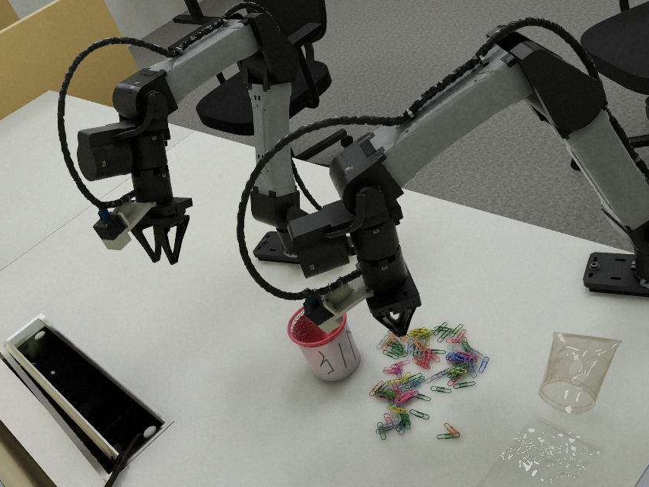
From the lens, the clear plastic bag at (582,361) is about 922 millimeters away.
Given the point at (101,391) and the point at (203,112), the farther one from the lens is the point at (203,112).
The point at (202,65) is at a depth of 1062 millimeters.
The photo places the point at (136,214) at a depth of 1023 millimeters.
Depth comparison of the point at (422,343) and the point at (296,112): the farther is the point at (296,112).
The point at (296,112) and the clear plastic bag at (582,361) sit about 1799 millimeters from each other.
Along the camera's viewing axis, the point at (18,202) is 1956 millimeters out.
